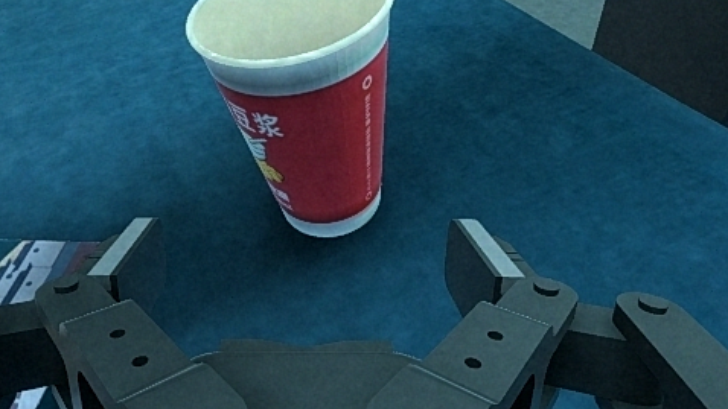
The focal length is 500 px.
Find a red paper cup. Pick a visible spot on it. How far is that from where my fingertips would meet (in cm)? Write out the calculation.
Where the fingertips would meet: pixel (305, 240), depth ~ 15.7 cm
Red paper cup: pixel (329, 57), depth ~ 16.5 cm
Forward = object depth - fingertip depth = 16.5 - 15.7 = 0.8 cm
Right of the fingertips ~ 0.8 cm
Down from the fingertips ~ -5.9 cm
Straight-line distance = sqrt(forward**2 + right**2 + down**2) = sqrt(0.8**2 + 0.8**2 + (-5.9)**2) = 6.0 cm
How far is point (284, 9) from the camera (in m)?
0.227
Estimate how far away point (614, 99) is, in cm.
28.1
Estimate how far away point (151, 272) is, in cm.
13.8
